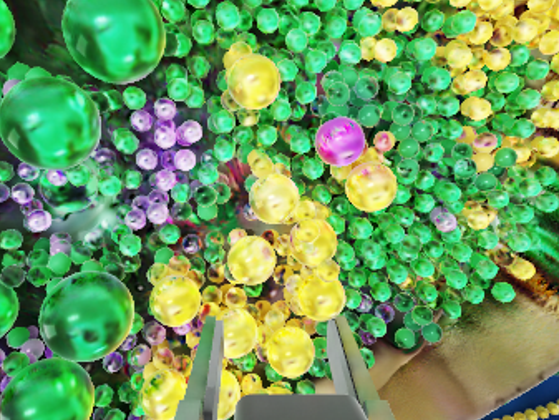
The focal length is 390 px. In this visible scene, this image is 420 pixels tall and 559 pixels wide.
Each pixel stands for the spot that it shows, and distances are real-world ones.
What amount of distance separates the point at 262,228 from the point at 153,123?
0.104 meters

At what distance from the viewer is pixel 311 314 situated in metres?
0.239

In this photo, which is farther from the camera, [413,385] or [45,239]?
[413,385]

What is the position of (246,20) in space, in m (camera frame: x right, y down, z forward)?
(-0.022, -0.120, 0.239)

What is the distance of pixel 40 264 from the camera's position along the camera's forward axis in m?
0.244

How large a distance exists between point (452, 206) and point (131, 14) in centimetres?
24.1

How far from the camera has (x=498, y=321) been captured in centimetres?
28.5

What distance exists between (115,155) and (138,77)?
0.078m

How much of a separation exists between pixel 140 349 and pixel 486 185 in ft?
0.849

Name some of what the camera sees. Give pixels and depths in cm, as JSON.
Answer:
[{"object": "gold bead", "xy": [256, 72], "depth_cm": 19.9}, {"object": "purple bead", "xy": [339, 131], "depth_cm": 22.1}]

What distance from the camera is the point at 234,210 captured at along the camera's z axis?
0.886 feet

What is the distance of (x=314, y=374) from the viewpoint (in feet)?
0.911

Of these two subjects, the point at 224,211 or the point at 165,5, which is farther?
the point at 224,211

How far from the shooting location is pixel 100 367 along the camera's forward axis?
27.1cm

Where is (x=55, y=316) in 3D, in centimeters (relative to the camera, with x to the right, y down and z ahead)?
(-11.7, 5.4, 19.3)

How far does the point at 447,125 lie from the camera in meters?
0.278

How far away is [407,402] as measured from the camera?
0.273 meters

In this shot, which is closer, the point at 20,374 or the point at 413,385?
the point at 20,374
